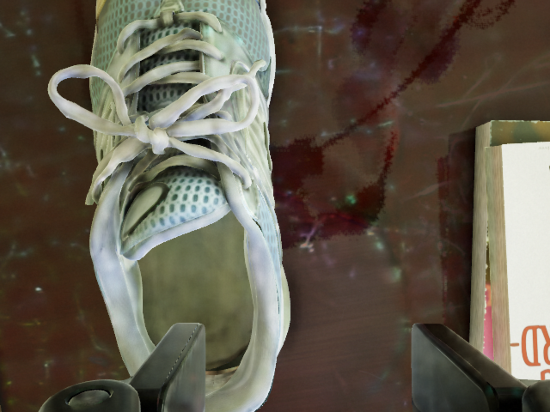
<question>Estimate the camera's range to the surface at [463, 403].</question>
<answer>Somewhere near 2.8 inches.</answer>
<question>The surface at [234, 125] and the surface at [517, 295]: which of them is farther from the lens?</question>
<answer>It's the surface at [517, 295].</answer>
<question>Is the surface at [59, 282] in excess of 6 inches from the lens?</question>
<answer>Yes.</answer>
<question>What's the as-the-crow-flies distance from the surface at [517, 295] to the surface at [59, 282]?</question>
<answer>roughly 10.4 inches</answer>
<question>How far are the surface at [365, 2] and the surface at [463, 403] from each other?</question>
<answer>I get 10.0 inches.</answer>
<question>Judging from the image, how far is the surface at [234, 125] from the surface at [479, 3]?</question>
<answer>That's roughly 7.9 inches.</answer>
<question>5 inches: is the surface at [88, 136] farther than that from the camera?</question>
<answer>Yes.</answer>
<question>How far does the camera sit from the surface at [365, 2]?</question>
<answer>It's 10.5 inches away.</answer>
